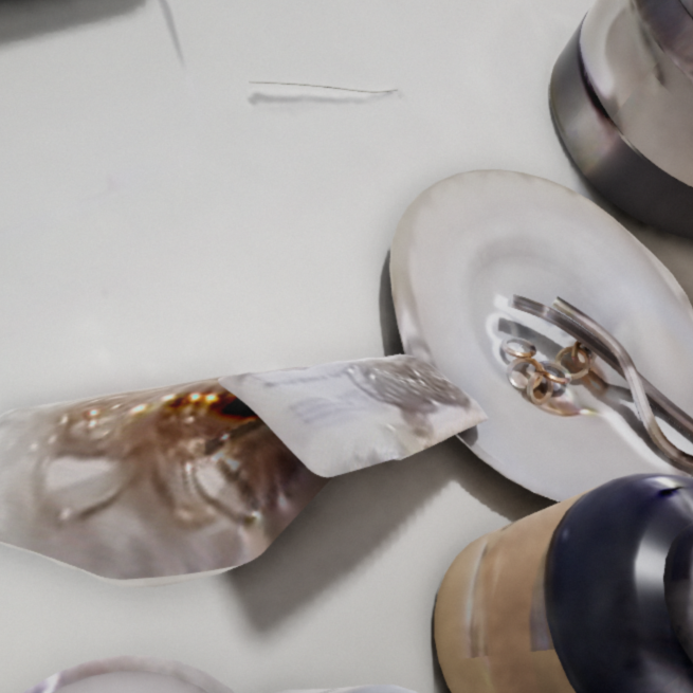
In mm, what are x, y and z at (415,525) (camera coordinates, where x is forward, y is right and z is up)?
(197, 17, -44)

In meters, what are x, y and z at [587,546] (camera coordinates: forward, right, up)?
(0.132, 0.041, -0.033)

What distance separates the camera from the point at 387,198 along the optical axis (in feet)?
0.78

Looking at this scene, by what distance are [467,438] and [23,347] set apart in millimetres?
111

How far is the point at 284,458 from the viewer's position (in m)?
0.17

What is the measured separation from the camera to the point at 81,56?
22.9cm

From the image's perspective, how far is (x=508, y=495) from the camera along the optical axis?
0.21m

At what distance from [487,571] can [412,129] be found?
0.15 metres

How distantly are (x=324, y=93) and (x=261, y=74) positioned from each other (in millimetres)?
21

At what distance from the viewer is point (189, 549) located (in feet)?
0.49

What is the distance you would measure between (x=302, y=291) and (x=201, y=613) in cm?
8.6

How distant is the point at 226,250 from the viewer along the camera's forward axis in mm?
215

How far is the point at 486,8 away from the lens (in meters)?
0.29

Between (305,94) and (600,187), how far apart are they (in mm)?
105

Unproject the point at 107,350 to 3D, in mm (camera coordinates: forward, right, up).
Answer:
(195, -59, 0)

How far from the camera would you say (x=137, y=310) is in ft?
0.66

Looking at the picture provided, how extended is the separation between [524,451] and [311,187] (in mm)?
99

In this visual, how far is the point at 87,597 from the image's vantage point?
17.2 centimetres
